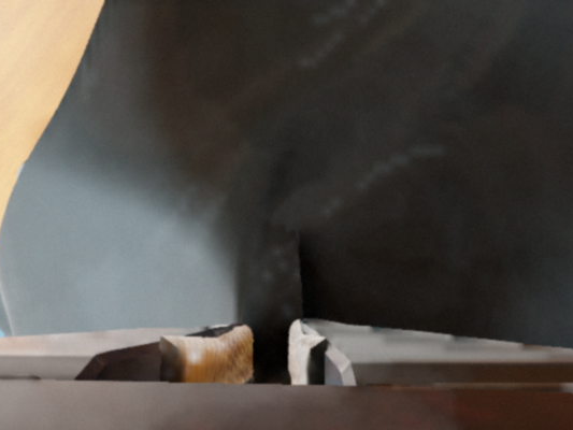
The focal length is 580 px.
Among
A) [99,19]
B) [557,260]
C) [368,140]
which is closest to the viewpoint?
[557,260]

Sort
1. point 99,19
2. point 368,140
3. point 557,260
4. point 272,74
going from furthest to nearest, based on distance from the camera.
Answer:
point 99,19 → point 272,74 → point 368,140 → point 557,260

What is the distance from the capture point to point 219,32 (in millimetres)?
134

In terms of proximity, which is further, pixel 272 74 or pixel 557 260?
pixel 272 74

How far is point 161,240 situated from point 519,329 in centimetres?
9.7

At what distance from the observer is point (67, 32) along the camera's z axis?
0.43 m

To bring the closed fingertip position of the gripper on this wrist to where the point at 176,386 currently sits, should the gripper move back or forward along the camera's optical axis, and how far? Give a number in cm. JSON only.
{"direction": "back", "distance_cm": 7.9}

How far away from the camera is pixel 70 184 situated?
17.3 centimetres

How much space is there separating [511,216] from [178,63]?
0.09 m

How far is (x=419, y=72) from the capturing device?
4.10 inches

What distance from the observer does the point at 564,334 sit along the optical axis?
0.09m

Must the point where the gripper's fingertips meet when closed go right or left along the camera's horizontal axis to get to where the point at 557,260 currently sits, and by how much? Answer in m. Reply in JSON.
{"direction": "right", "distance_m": 0.043}

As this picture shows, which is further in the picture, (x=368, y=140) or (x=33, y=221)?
(x=33, y=221)

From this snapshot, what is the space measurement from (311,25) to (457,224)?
0.05 metres

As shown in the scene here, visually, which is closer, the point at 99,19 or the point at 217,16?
the point at 217,16

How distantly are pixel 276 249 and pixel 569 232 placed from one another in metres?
0.05

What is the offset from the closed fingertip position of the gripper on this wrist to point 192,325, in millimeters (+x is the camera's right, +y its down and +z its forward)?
(-22, 2, 41)

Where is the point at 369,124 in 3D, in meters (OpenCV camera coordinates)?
(0.016, -0.017, 0.109)

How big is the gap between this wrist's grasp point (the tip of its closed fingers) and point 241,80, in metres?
0.07

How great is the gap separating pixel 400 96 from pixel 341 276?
1.39 inches

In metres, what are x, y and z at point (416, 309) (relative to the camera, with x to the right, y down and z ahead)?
(0.022, 0.016, 0.096)

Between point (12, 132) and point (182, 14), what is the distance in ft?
1.20

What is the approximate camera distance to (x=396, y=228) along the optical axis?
99mm

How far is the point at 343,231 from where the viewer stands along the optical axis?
102 millimetres

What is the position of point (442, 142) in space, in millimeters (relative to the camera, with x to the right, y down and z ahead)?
(27, -13, 99)

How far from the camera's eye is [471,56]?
0.316ft

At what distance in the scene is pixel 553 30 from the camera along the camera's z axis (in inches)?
3.40
